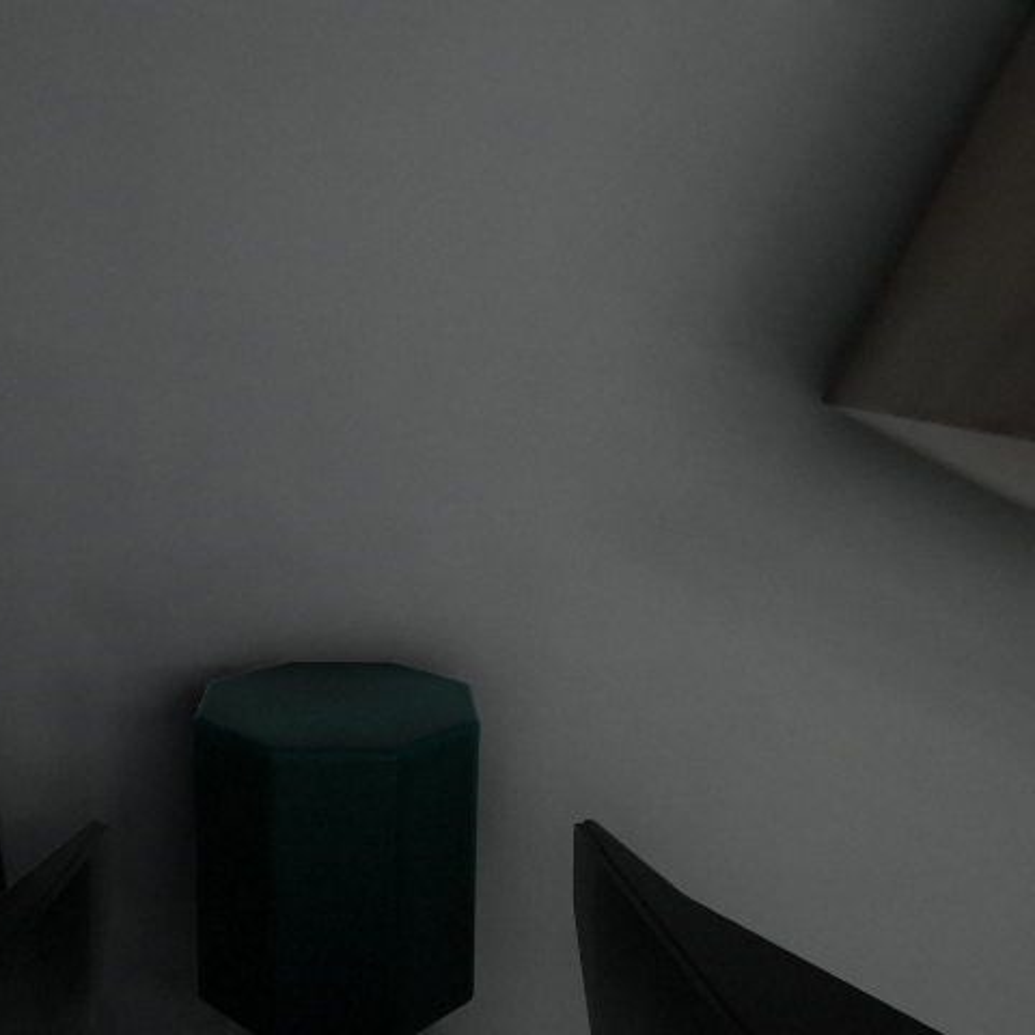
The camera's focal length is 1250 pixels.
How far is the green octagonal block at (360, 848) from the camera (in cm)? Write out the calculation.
Actual size ≈ 3.7 cm
Opposite edges: (194, 848), (476, 848)
Apparent size = 476 − 194 = 282 px
Depth = focal length × actual size / apparent size = 1250 × 3.7 / 282 = 16.4 cm
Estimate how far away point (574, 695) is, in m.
0.190
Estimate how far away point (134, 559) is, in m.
0.188
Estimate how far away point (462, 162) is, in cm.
17.8
